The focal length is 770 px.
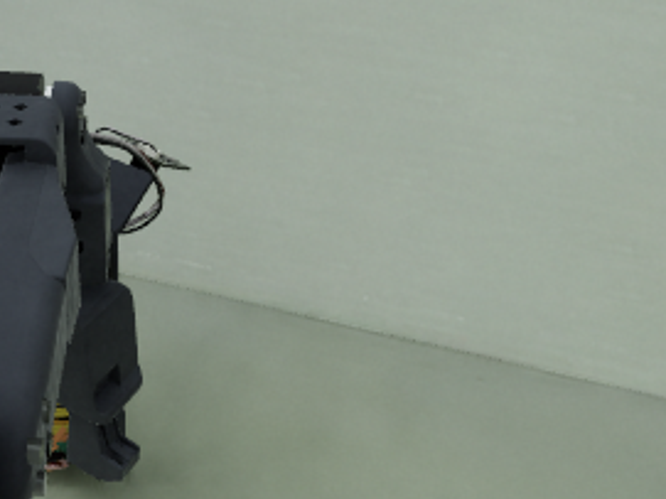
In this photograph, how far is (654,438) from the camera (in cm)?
45.7

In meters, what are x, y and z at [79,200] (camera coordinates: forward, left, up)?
(0.254, 0.087, 0.017)

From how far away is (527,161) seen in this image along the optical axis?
43.6 cm

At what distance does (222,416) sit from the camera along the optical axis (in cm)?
41.6

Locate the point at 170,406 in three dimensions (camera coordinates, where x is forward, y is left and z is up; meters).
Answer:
(0.416, 0.090, -0.086)

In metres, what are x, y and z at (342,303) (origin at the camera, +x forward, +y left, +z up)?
(0.500, -0.005, -0.034)

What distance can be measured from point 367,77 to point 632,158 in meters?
0.14

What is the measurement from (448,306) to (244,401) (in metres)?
0.14

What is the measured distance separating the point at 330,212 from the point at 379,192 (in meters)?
0.03

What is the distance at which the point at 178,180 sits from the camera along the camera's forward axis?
0.48m

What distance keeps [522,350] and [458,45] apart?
193 millimetres

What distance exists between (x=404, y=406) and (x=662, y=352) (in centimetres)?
15.4

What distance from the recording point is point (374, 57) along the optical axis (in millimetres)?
422

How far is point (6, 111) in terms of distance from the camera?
214 millimetres

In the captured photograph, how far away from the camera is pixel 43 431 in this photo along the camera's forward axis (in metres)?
0.15

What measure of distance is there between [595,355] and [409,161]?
16.3 cm

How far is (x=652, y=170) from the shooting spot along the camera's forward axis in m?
0.43

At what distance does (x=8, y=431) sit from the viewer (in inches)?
5.36
